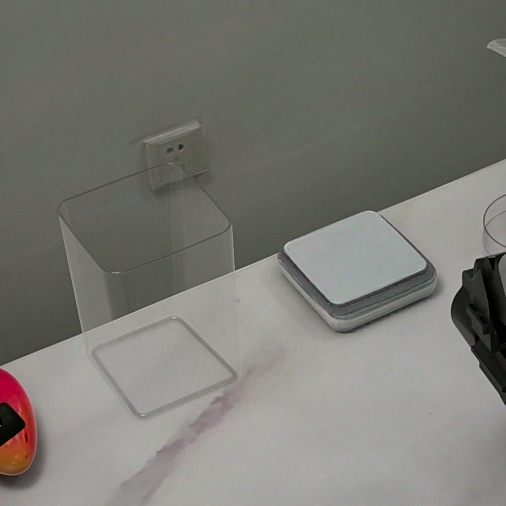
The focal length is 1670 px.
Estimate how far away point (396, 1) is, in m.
2.454
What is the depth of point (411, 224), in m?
1.620
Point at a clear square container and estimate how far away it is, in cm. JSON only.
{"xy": [160, 217], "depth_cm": 146.8}
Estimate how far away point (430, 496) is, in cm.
134.4
